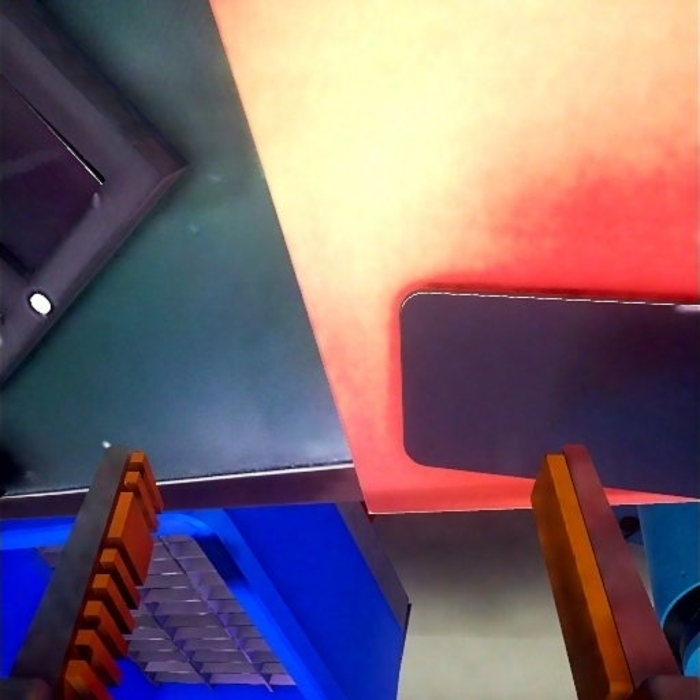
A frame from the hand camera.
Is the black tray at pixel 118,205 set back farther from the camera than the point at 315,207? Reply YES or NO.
YES

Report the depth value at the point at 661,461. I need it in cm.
Depth: 23.3 cm.

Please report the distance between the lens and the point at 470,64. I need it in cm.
I'd say 19.2 cm.

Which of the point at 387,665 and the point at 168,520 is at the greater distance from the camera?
The point at 387,665 is farther.

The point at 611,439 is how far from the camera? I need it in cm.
Estimated at 23.4 cm.

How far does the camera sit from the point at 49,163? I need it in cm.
The depth is 29.3 cm.

